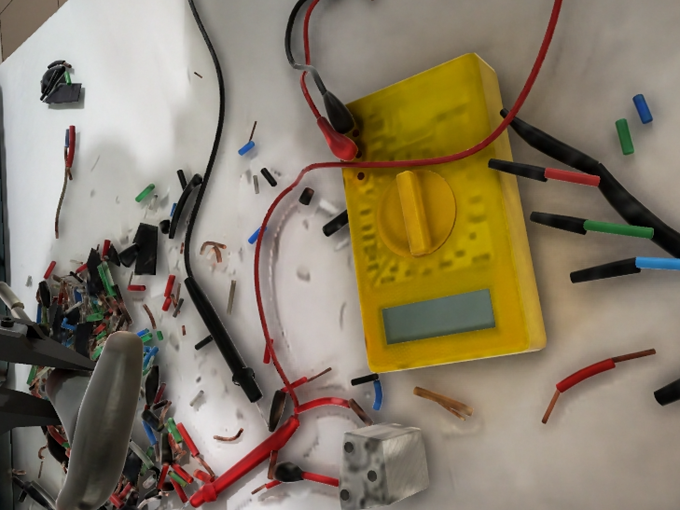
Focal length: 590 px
Out of the silver-grey block seen at (381,475) and the surface at (130,287), which is closer in? -> The silver-grey block seen at (381,475).
What is the true 3D distance from the black taped cable seen at (539,139) to the surface at (484,449)? -> About 132 millimeters.
For this image, determine the depth of the black taped cable seen at (539,139). -> About 228 millimeters.
